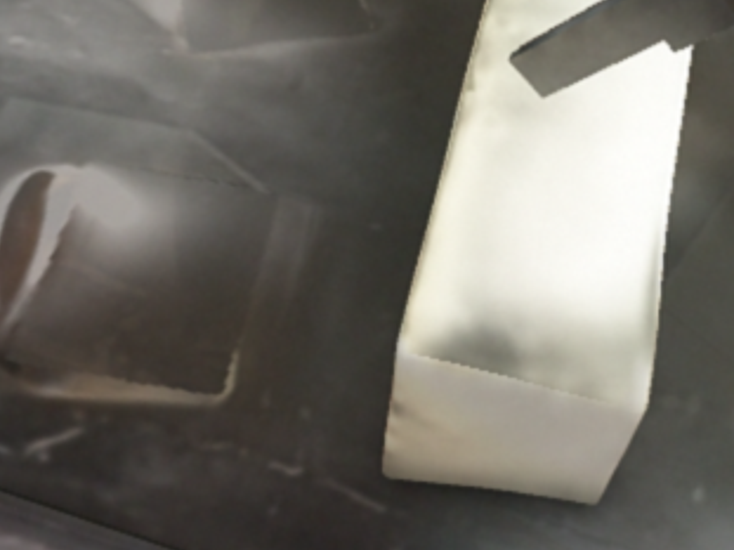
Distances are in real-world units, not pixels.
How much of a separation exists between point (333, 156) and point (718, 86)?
0.572 feet

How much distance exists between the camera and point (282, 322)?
0.425 m

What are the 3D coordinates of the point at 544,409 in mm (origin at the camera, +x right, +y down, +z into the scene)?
(53, 40, 333)

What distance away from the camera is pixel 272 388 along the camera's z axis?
0.411 metres

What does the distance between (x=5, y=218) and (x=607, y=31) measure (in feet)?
0.812

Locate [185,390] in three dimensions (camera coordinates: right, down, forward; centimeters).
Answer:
(-6.1, 4.0, 41.1)

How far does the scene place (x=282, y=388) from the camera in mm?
411

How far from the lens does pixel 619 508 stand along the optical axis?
1.267ft

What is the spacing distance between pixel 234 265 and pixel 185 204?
0.111 feet

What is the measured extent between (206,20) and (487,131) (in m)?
0.192

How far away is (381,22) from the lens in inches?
19.74

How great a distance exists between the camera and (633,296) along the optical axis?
0.328 meters

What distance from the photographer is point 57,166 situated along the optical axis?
1.508ft

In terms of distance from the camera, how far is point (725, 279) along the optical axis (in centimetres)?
43.3

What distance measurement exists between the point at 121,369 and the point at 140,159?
91mm

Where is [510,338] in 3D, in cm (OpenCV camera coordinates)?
(4.2, 1.8, 32.4)

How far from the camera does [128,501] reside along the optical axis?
0.391m
